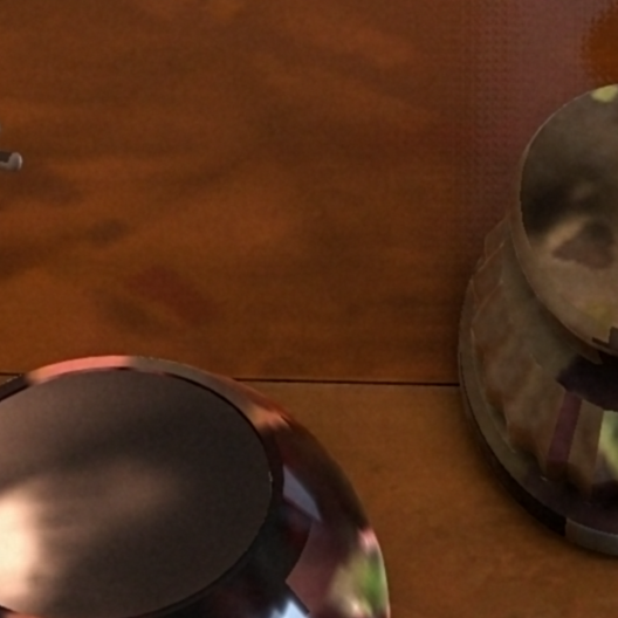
The segment joining pixel column 536, row 357 and the dark burgundy round container at column 155, row 536 has a length of 8.8 cm.
The photo places the dark burgundy round container at column 155, row 536 at a depth of 25.0 cm.
The distance from the camera to pixel column 420, row 227 is 37.4 cm.
In the comparison between pixel column 83, row 169 and pixel column 524, row 164, the closer to the camera is pixel column 524, row 164.
In the real scene, pixel column 524, row 164 and pixel column 420, row 227 are separated by 4.9 cm, point to point.
Pixel column 451, row 196 and pixel column 26, row 142 are 8.4 cm apart.
Along the camera's viewing axis, pixel column 536, row 357 is 31.6 cm out.
Pixel column 83, row 169 lies at a distance from pixel column 616, row 277 of about 12.4 cm.
